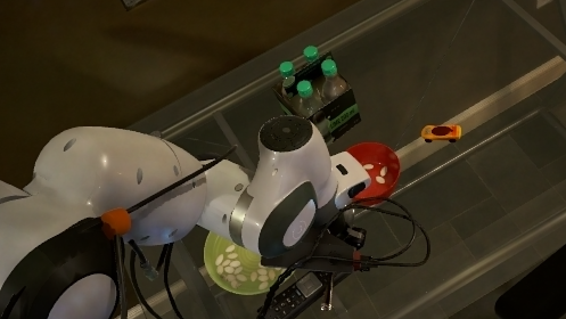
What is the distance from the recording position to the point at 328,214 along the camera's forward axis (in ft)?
3.417

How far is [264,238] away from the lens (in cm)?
92.1

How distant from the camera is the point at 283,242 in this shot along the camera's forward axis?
3.065 feet

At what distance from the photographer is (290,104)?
1.390 m

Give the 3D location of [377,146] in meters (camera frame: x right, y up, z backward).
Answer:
(0.172, 0.024, -1.342)

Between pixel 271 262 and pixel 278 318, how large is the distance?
0.209m

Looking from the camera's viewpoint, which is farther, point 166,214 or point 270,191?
point 270,191

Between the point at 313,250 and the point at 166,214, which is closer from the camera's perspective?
the point at 166,214

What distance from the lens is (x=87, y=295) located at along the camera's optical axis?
1.894 feet

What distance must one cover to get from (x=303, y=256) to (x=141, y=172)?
405mm

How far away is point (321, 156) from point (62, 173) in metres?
0.395

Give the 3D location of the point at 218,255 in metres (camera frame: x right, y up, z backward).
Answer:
(-0.116, -0.173, -1.341)

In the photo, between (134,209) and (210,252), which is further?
(210,252)

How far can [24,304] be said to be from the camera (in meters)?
0.556

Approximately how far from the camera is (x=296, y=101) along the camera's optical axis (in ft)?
4.519

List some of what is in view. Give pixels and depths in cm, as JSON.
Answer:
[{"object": "yellow toy car", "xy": [441, 133], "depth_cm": 135.1}, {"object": "bottle", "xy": [313, 103], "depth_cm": 132.7}, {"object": "green plate", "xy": [213, 242], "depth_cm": 135.5}]

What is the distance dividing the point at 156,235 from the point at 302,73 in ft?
2.199

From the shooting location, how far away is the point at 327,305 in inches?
46.50
